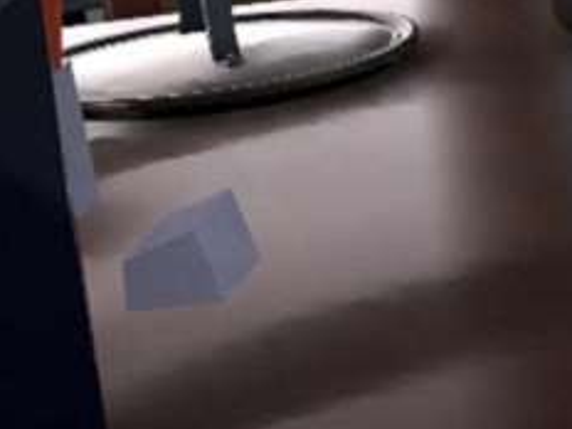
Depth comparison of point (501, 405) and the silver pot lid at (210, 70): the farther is the silver pot lid at (210, 70).
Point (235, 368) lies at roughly 41 centimeters from the camera.
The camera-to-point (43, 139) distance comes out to 34 centimeters.
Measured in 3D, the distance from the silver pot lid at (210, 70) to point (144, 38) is 12 centimeters.
